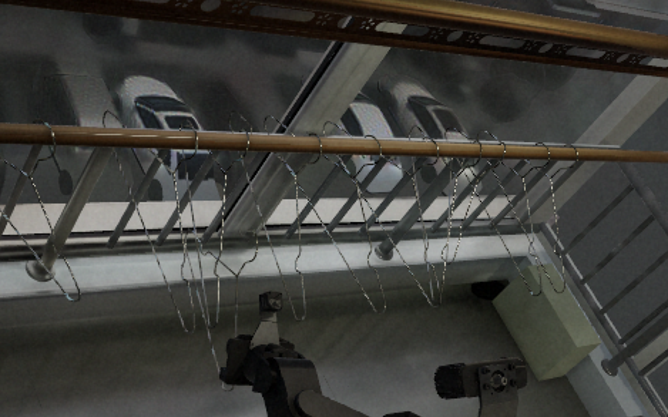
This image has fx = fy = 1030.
(1) Tell me whether the point at (160, 131) is closer to the camera than the point at (39, 269).
[A] No [B] Yes
Solution: B
(2) Which has the lower depth value, the tan hanging rod located at (564, 155) or the pale green box located at (566, 335)?
[A] the pale green box [B] the tan hanging rod
Solution: B
(3) Estimate the distance between the camera and the point at (259, 367).
[A] 5 feet [B] 3 feet [C] 1 foot [D] 8 feet
Solution: A
(4) How far from the camera would you say the point at (624, 30) is?
[A] 5 feet [B] 2 feet [C] 9 feet [D] 3 feet
Solution: A
(5) what is distance of the point at (621, 192) to the camera
[A] 4 feet [B] 11 feet [C] 17 feet [D] 6 feet
Solution: B
(6) farther from camera: the point at (580, 64) than the point at (342, 242)?
[A] Yes [B] No
Solution: B
